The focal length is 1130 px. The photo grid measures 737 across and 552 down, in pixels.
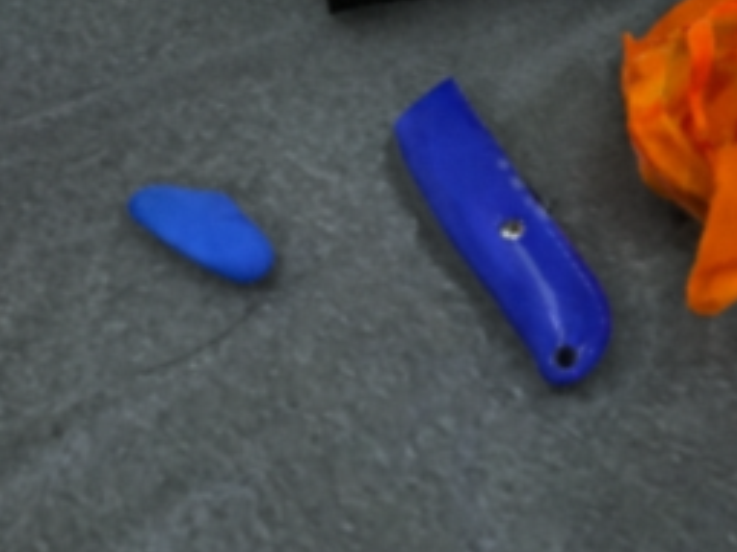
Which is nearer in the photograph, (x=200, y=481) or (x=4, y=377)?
(x=200, y=481)

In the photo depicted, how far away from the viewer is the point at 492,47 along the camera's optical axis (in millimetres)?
453

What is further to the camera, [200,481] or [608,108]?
[608,108]

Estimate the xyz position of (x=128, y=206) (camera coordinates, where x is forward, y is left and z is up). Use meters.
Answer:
(0.411, 0.086, 0.025)

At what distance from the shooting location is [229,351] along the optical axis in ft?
1.214

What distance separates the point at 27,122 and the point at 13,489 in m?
0.172

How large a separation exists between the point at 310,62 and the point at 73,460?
195 millimetres

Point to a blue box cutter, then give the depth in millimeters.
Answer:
[498, 235], 370 millimeters

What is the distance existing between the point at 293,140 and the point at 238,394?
0.376 feet

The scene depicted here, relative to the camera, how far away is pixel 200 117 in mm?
446

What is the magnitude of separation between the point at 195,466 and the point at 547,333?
11.5 cm

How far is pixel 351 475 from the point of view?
1.097ft

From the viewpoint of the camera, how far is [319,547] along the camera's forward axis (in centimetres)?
32.0

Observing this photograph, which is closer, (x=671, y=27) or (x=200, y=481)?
(x=200, y=481)

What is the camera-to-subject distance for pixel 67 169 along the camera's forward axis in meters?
0.439

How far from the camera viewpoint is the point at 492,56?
450 millimetres

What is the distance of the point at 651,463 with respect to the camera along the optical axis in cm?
32.4

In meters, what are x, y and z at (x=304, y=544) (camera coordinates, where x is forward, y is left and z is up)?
(0.321, 0.018, -0.077)
